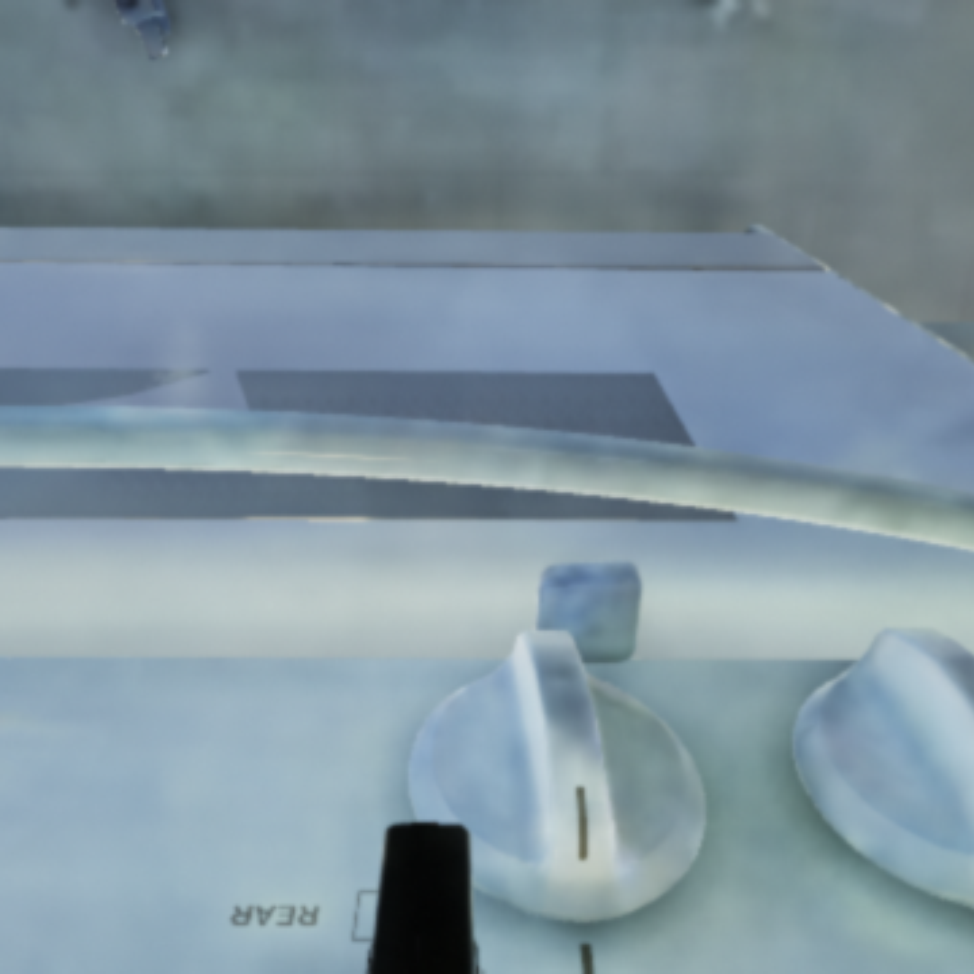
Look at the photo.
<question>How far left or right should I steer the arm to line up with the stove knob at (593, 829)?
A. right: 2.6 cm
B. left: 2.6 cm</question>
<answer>A</answer>
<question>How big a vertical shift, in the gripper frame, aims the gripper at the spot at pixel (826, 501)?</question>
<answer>up: 0.7 cm</answer>
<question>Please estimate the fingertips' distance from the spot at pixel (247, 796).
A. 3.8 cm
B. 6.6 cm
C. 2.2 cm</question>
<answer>B</answer>
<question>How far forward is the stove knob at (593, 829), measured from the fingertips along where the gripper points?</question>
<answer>2.0 cm</answer>
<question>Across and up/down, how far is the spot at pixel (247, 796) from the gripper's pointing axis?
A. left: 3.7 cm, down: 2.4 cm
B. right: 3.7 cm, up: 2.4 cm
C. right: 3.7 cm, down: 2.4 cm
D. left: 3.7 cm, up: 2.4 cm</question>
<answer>A</answer>
